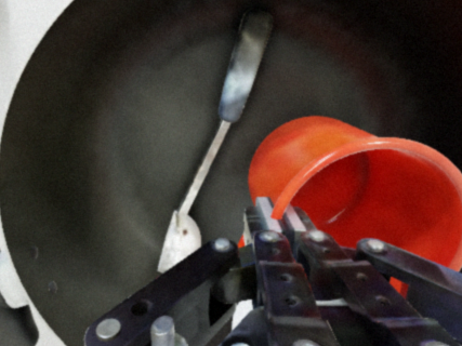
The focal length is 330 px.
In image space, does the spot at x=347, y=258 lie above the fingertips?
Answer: no
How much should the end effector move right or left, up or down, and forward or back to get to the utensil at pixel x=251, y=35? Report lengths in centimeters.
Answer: 0.2 centimetres to the left / 8.8 centimetres up / 6.9 centimetres forward
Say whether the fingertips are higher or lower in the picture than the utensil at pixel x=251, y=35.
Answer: lower
